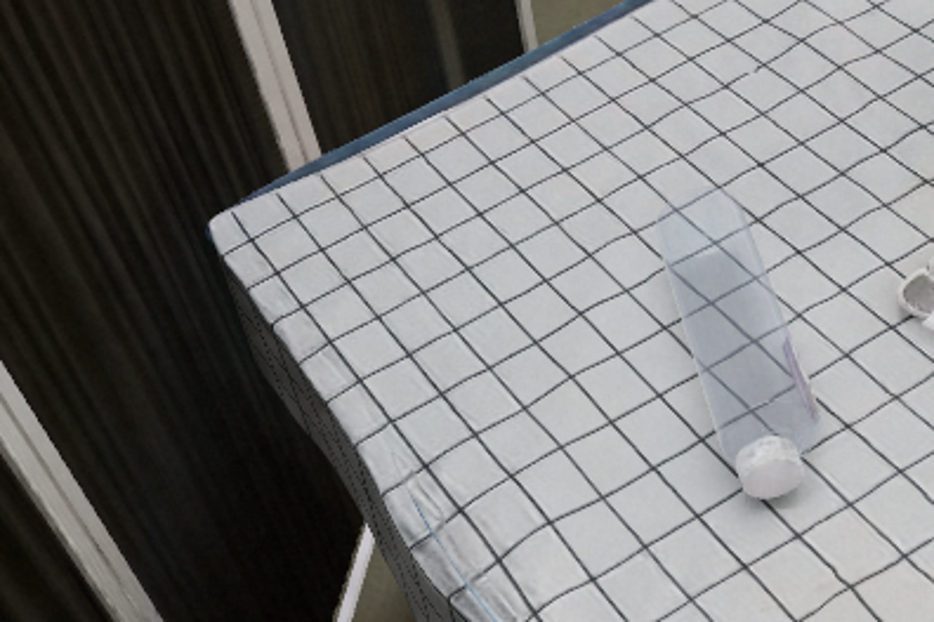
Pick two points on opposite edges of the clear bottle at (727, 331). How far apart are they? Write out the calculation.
True size ≈ 6.0 cm
Edges: (689, 344), (781, 313)
Size in pixels = sqrt((781 - 689)^2 + (344 - 313)^2) = 97 px
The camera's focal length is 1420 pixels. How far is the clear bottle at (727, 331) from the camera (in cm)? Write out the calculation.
Distance from the camera = focal length * true size / size in pixels = 1420 * 6.0 / 97 = 87.8 cm
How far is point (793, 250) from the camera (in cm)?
99.6
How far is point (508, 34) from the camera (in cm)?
183.6
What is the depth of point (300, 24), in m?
1.394
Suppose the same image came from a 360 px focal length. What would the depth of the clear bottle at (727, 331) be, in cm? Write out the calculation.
Distance from the camera = focal length * true size / size in pixels = 360 * 6.0 / 97 = 22.3 cm
